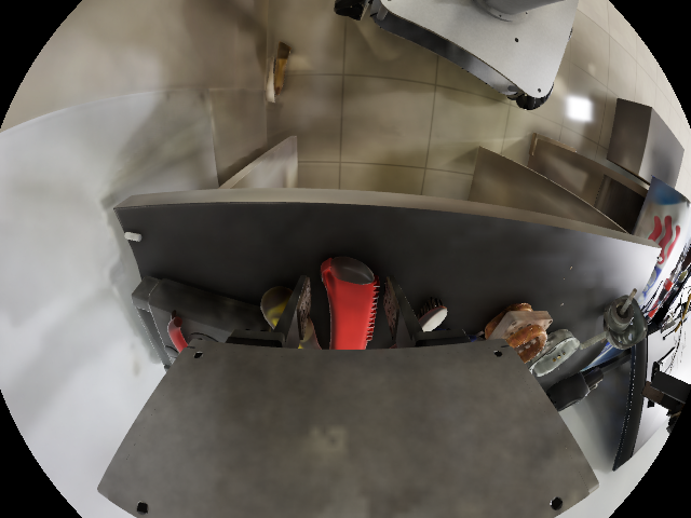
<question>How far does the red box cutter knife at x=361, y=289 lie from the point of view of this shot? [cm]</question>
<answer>18.7 cm</answer>
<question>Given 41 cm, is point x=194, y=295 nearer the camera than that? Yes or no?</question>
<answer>yes</answer>
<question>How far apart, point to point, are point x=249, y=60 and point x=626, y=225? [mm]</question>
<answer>1342 mm</answer>
